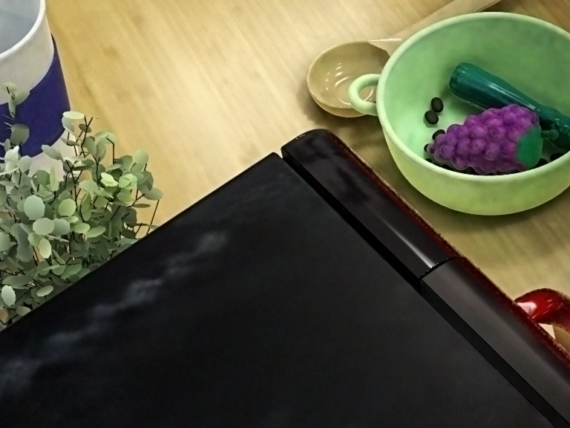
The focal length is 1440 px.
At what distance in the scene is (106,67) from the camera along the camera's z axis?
111.1cm

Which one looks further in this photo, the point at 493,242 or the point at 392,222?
the point at 493,242

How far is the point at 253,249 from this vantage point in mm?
620

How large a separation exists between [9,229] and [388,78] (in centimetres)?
31.3

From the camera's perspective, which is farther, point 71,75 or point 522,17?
point 71,75

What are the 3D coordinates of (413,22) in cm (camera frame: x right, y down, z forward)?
(9.9, -14.6, 110.6)

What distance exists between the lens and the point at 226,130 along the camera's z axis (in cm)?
105.8

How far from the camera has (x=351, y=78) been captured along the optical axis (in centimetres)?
107.1

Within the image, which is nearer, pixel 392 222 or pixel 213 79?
pixel 392 222

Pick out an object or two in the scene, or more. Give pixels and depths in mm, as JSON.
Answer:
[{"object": "green plant", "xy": [48, 194], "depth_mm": 776}]

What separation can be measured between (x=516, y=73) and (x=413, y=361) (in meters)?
0.515

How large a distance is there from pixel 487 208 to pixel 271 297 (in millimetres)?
386

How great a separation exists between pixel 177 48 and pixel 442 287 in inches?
22.26

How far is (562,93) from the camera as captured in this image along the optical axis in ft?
3.388

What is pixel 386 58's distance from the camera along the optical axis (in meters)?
1.064

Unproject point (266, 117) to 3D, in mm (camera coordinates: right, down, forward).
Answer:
(-14, -71, 1061)

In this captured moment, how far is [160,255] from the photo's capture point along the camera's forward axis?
24.63 inches

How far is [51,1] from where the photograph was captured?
1164mm
